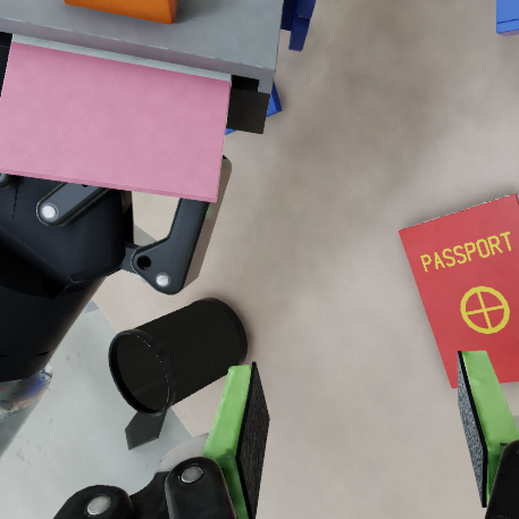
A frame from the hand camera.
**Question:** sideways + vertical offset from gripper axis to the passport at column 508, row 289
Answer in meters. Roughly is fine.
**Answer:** Move 0.10 meters right and 0.07 meters down.

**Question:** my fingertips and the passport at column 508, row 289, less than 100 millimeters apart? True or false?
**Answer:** false

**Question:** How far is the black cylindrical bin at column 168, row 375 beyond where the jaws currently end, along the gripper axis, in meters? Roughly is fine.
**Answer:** About 0.22 meters along the axis.

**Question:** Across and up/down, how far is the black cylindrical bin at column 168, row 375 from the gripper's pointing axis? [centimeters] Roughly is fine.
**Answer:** Move the gripper 15 centimeters left and 17 centimeters down.

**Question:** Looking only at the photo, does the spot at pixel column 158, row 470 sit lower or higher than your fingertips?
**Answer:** The spot at pixel column 158, row 470 is lower in the photo.

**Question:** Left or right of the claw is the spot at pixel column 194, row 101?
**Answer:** My answer: left.

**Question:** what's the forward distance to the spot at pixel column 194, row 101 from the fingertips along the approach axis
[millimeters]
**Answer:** 26 millimeters along the approach axis.

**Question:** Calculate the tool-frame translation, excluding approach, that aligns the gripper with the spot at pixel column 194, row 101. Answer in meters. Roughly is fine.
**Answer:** The in-plane displacement from the gripper axis to the spot at pixel column 194, row 101 amounts to 0.05 meters left and 0.08 meters up.

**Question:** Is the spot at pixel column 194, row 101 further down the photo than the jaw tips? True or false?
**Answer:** False.

